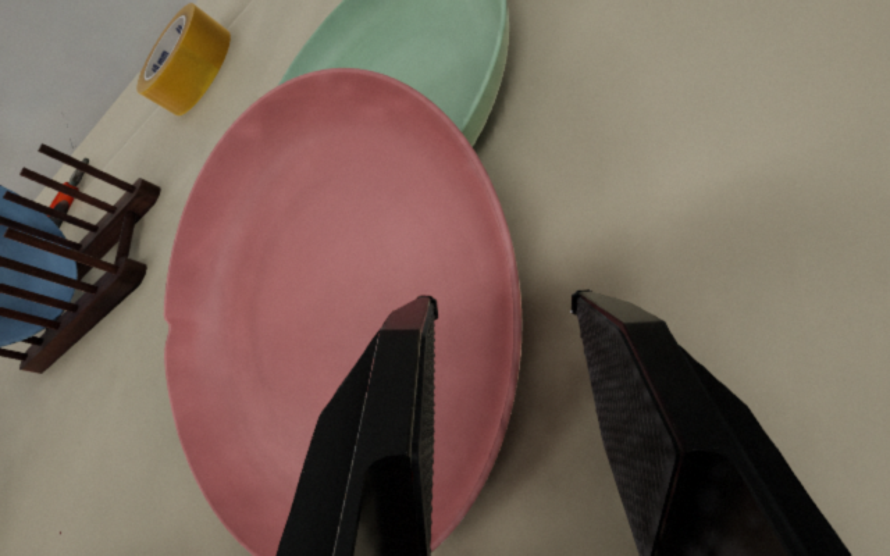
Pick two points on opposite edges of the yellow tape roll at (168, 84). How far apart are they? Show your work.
Real span ≈ 10.8 cm
Edge pixels: (158, 105), (211, 17)
Span in the image = √((211 − 158)² + (105 − 17)²) = 103 px
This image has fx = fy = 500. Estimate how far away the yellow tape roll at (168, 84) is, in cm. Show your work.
Depth = focal length × real span ÷ span in the image = 500 × 10.8 ÷ 103 = 52.4 cm
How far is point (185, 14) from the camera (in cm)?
53.1
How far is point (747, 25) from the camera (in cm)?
17.3
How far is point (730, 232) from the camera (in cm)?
15.2
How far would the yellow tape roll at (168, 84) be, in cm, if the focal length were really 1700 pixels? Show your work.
Depth = focal length × real span ÷ span in the image = 1700 × 10.8 ÷ 103 = 178.3 cm
